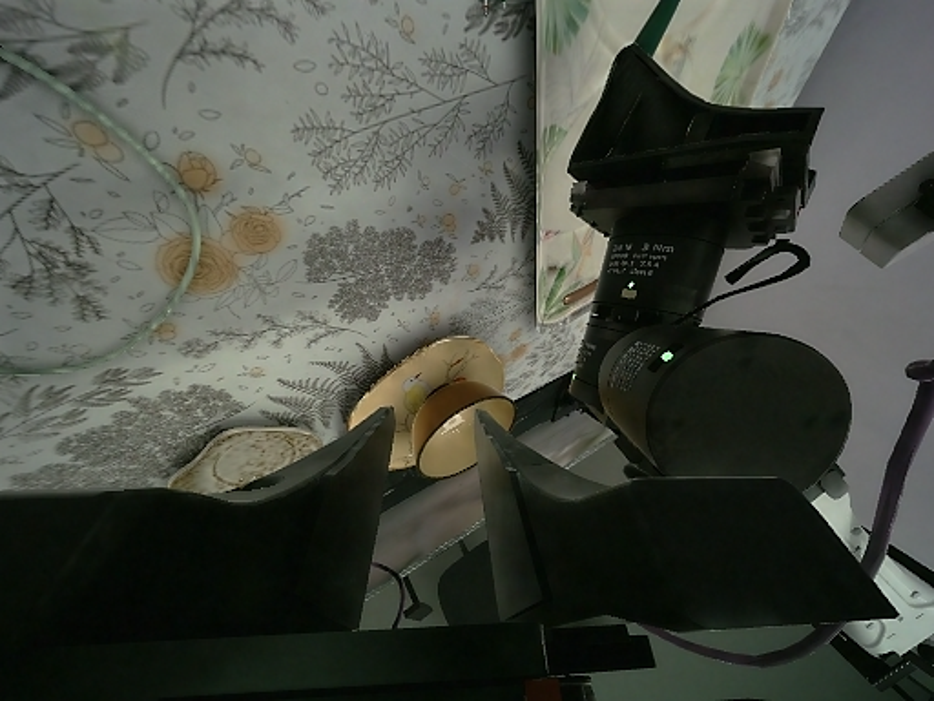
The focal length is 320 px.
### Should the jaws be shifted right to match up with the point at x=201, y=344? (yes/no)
No.

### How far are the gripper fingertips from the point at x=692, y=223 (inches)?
5.8 in.

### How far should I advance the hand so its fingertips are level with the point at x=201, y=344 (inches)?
3.5 in.

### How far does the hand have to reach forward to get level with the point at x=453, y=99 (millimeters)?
195 mm.

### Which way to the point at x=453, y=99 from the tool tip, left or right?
Right.

